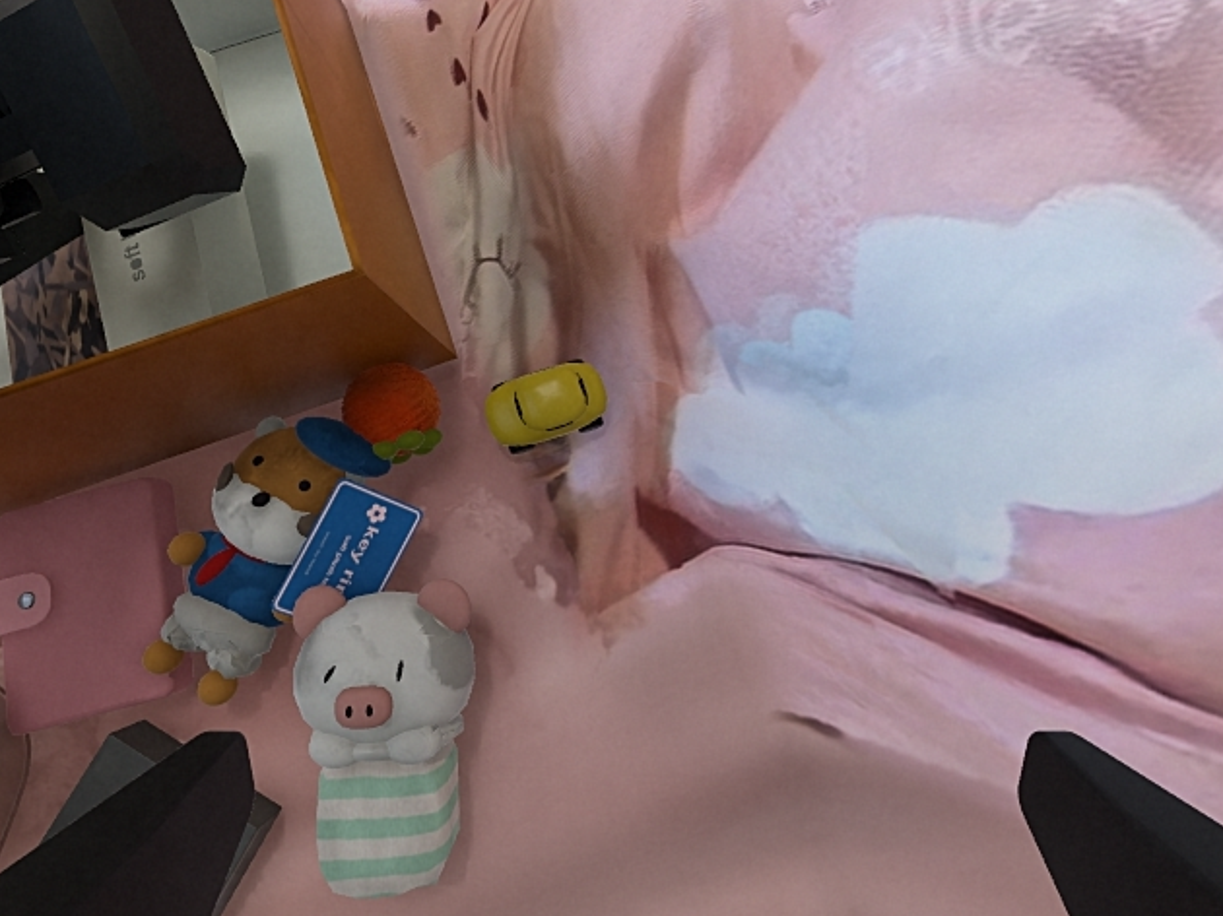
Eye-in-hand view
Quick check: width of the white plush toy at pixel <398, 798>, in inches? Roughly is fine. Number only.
2
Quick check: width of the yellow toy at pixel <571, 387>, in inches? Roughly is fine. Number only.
1
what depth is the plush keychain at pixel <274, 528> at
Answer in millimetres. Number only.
259
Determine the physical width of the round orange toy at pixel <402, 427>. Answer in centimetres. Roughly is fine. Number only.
4
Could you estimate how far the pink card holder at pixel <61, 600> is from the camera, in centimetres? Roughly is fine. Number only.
28
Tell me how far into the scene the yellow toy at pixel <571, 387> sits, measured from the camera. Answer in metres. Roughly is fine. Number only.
0.29
